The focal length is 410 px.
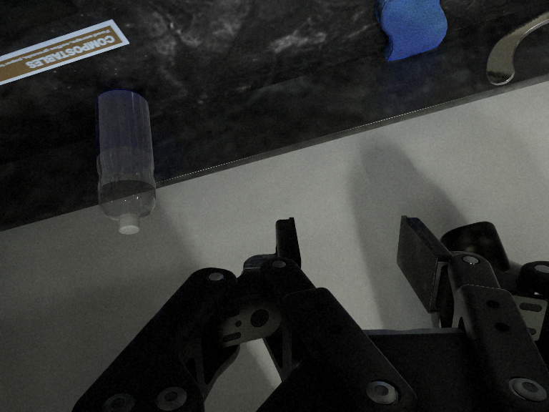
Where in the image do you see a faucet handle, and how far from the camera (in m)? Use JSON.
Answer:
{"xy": [499, 68], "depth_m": 0.468}

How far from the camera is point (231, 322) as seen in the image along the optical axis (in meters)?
0.12

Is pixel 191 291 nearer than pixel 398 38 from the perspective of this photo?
Yes

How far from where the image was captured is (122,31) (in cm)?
43.3

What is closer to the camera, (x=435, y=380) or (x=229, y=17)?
(x=435, y=380)

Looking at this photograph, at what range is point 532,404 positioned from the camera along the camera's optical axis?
6.9 centimetres

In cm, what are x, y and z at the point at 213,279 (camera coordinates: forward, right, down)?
(11.6, -1.7, 2.1)

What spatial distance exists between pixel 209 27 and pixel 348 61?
7.70 inches

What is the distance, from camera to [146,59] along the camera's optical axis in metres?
0.47

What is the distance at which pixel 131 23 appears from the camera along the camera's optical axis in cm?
42.7

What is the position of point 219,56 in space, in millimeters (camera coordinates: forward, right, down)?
(492, -67, -181)

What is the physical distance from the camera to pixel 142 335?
0.305 feet

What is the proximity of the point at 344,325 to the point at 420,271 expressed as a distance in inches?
2.73

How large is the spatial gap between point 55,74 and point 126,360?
48.0 centimetres

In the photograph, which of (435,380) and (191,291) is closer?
(435,380)

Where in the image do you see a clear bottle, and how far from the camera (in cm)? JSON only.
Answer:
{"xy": [122, 164], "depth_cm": 46.1}

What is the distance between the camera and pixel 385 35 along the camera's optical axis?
51.4 cm

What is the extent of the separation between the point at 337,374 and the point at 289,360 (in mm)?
30

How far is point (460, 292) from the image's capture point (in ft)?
0.34
